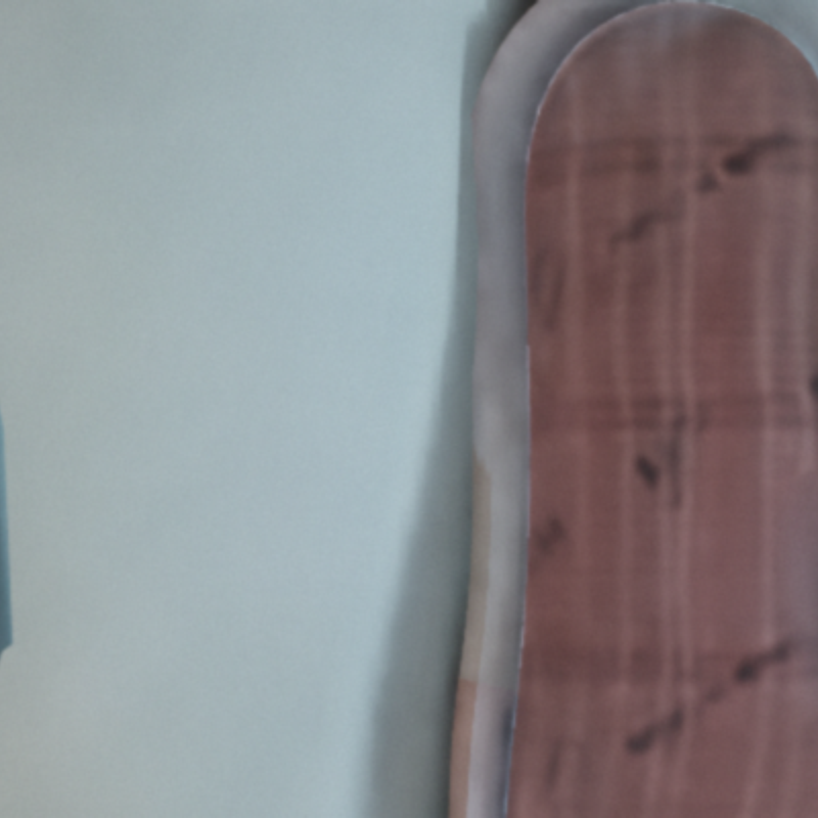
Along the direction of approach, how far does the surface at <604, 745> lie ahead of the tips?
(A) 0.087m
(B) 0.058m
(C) 0.130m
Answer:
A
Along the direction of approach, how far does the surface at <557, 281> lie ahead of the tips?
(A) 0.122m
(B) 0.037m
(C) 0.067m
Answer:
A
In the gripper's own frame, what's the up/down move from the current aim to the surface at <604, 745>?
(A) 0.084m up
(B) 0.084m down
Answer:
B
can u tell if the surface at <604, 745> is left or right of gripper
(A) right
(B) left
Answer:
A
gripper has to go left to reach the surface at <557, 281>?
(A) No
(B) Yes
Answer:
A
